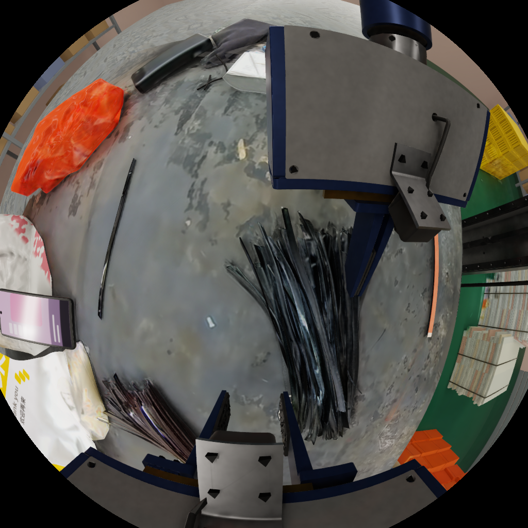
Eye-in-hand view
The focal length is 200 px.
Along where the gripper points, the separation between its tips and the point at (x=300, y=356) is 1.1 inches.
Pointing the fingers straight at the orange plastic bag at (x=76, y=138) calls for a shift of 11.6 inches left and 12.6 inches up.
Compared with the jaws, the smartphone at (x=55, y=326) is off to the left.
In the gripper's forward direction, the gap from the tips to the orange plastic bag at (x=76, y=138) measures 0.5 inches.
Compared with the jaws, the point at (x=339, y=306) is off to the right.
